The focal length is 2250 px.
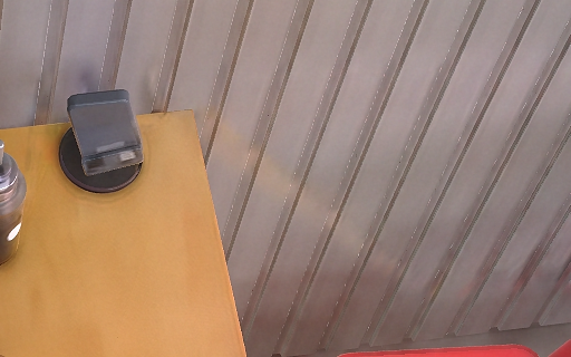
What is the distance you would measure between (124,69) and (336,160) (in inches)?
15.11

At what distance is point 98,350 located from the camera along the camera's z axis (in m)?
2.354

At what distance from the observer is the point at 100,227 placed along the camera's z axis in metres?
2.423

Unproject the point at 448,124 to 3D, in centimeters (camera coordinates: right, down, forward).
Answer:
(19.4, -6.4, 267.0)

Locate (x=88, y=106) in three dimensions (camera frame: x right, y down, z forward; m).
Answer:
(-0.199, -0.073, 2.275)

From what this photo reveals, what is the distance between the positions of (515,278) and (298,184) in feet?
1.672

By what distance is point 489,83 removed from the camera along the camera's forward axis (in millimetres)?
2612

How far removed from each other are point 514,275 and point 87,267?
0.899m

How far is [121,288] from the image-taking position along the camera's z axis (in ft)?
7.849

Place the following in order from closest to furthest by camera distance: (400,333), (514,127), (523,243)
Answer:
(514,127)
(523,243)
(400,333)

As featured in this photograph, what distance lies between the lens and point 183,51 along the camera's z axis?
239.5 cm

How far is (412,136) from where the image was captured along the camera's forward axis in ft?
8.840

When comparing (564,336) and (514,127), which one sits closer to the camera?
(514,127)

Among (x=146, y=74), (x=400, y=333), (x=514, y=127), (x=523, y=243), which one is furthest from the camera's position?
(x=400, y=333)

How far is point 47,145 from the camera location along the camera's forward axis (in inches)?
96.79

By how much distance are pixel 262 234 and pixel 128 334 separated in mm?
499

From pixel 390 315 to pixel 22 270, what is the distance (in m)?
0.893

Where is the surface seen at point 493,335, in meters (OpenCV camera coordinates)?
(0.305, 0.229, 3.295)

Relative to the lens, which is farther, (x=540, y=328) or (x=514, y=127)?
(x=540, y=328)

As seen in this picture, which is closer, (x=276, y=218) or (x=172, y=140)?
(x=172, y=140)

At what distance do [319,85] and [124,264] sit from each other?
31.0 centimetres

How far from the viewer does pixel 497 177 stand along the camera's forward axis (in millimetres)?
2836

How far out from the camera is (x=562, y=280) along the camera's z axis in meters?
3.194
